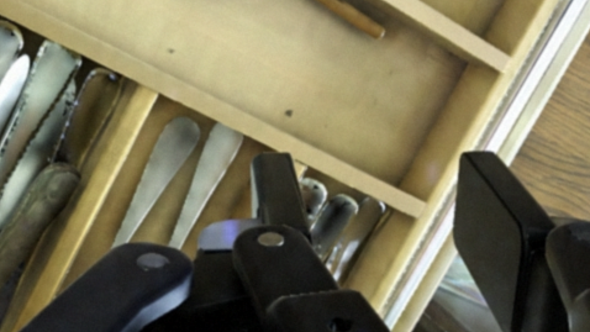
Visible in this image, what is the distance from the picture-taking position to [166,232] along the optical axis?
457 millimetres

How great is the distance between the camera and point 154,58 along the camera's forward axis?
16.69 inches

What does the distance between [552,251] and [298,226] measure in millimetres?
39

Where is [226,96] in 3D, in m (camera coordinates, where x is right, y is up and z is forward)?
(-0.039, 0.039, 0.446)

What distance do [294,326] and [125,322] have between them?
24mm

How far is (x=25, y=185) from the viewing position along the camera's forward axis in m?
0.413

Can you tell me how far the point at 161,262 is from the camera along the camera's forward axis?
0.116m

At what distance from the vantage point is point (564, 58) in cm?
48.2

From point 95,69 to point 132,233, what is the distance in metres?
0.095

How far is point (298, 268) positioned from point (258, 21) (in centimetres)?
33.9

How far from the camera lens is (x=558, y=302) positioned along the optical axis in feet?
0.422

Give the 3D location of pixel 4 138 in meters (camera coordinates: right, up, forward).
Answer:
(-0.151, 0.014, 0.401)

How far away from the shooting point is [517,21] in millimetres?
476

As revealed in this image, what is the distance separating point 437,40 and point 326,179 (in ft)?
0.342

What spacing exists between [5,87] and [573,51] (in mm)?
322

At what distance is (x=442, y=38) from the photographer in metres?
0.458

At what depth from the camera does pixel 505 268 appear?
0.473 ft

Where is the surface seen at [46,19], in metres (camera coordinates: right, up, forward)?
(-0.118, 0.070, 0.365)
